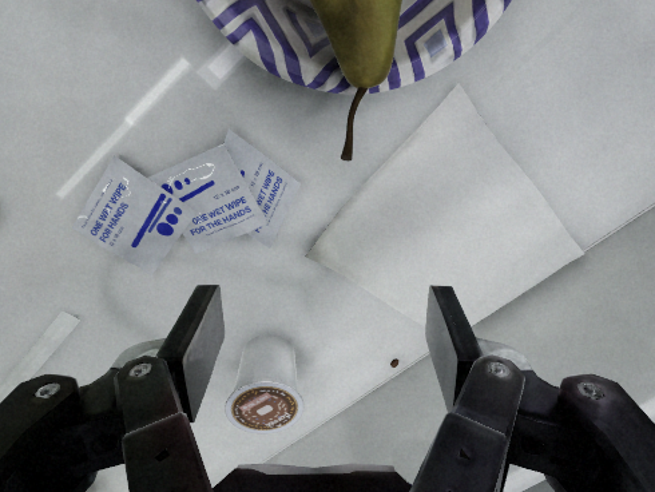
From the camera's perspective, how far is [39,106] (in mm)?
218

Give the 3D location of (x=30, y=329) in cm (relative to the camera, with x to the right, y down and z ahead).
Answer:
(-19.6, 5.4, 29.7)

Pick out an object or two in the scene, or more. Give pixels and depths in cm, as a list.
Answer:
- wipe packet [222, 203]: 25.1 cm
- white napkin [429, 214]: 26.9 cm

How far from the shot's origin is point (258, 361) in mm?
291

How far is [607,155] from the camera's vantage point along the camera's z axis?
10.10 inches

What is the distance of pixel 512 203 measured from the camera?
26.9 cm

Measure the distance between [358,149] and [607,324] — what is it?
0.180 m

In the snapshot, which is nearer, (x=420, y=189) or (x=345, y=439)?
(x=420, y=189)

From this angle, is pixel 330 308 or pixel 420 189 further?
pixel 330 308

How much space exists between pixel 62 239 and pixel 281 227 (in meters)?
0.129

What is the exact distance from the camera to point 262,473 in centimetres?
8.6

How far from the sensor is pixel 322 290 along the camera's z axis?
298 mm

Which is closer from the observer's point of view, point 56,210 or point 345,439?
point 56,210

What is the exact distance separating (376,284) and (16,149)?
0.730 feet

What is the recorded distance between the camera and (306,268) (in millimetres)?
286

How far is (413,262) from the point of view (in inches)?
11.37

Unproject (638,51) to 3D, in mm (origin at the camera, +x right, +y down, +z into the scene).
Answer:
(170, -107, 223)

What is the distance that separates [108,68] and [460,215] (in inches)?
8.41
